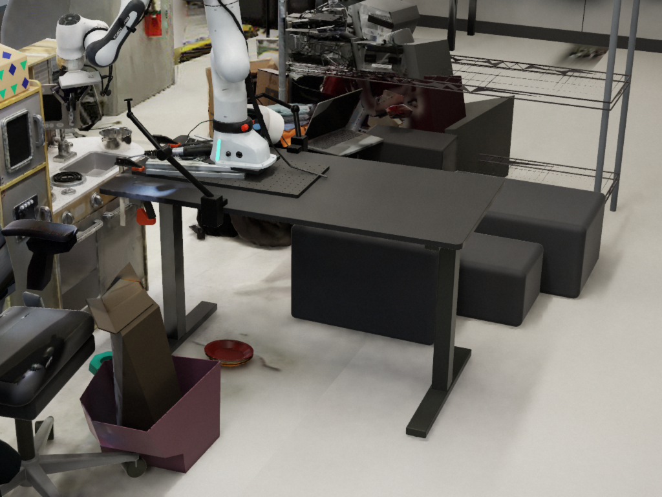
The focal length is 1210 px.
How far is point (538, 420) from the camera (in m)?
3.997
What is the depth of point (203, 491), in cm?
360.1
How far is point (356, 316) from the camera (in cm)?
452.0
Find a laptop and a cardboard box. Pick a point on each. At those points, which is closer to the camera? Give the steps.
Laptop: pixel (331, 111), depth ≈ 515.3 cm
Cardboard box: pixel (145, 404), depth ≈ 354.8 cm
Comparison: 354.8 < 515.3
Answer: cardboard box
